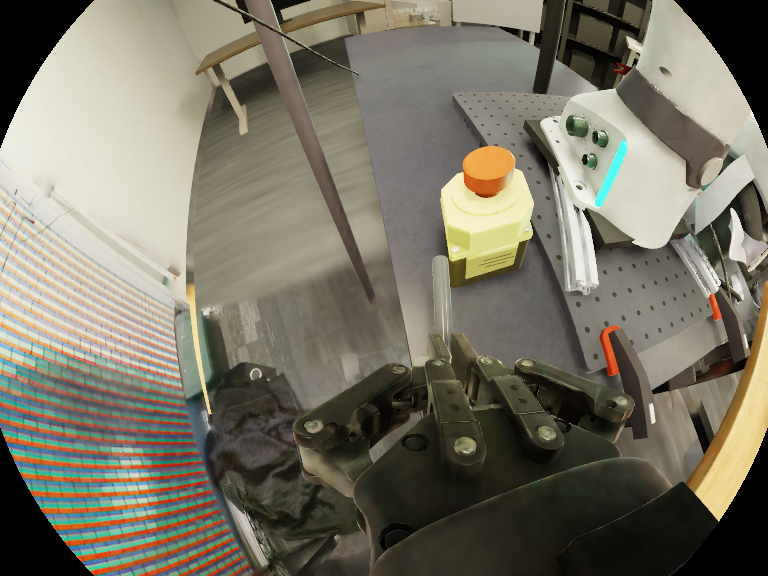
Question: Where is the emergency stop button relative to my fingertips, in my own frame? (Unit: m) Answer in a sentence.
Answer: Getting the fingertips onto the emergency stop button requires moving 0.043 m to the right, 0.091 m up and 0.058 m forward.

